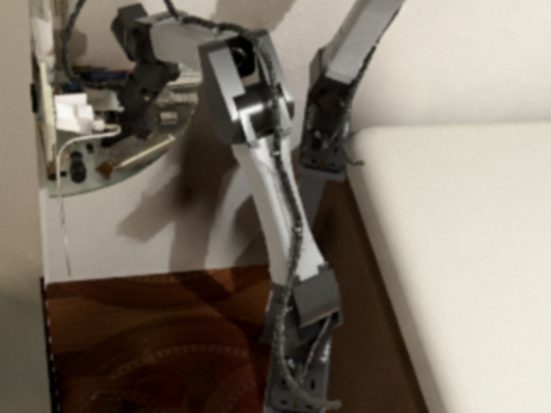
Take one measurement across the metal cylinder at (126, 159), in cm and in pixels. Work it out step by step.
Real span ≈ 13.4 cm
Opposite edges: (99, 174), (168, 137)
Apparent span = √((168 - 99)² + (174 - 137)²) = 78 px
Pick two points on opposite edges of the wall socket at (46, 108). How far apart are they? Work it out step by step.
Real span ≈ 13.3 cm
Opposite edges: (42, 63), (52, 161)
Apparent span = √((52 - 42)² + (161 - 63)²) = 99 px
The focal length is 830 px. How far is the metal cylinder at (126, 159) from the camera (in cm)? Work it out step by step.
Distance from the camera = focal length · real span / apparent span = 830 · 13.4 / 78 = 142.6 cm
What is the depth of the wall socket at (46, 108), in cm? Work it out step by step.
Distance from the camera = focal length · real span / apparent span = 830 · 13.3 / 99 = 111.5 cm
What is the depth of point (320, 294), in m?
1.094
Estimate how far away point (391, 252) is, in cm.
160.6
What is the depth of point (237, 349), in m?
2.032
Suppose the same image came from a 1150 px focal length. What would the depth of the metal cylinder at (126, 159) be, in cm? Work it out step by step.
Distance from the camera = focal length · real span / apparent span = 1150 · 13.4 / 78 = 197.6 cm
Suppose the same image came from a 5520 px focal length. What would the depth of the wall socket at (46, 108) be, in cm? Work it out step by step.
Distance from the camera = focal length · real span / apparent span = 5520 · 13.3 / 99 = 741.6 cm
